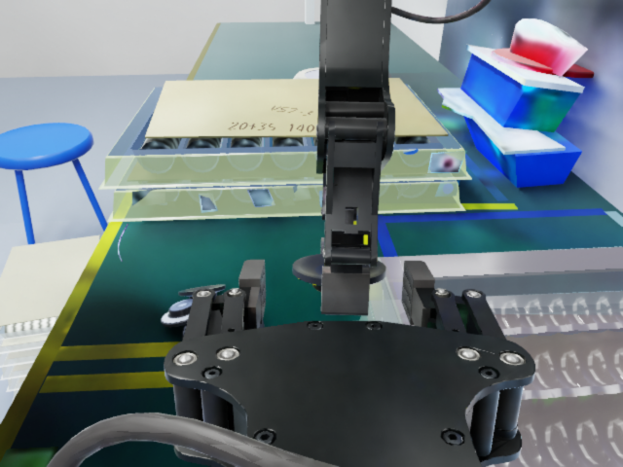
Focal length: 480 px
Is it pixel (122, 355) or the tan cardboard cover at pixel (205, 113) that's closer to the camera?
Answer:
pixel (122, 355)
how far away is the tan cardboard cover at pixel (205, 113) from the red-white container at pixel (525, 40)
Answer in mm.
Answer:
439
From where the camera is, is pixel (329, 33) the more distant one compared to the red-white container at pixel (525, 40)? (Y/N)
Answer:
N.
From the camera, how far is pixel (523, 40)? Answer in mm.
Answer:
651
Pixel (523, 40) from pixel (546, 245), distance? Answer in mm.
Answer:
314
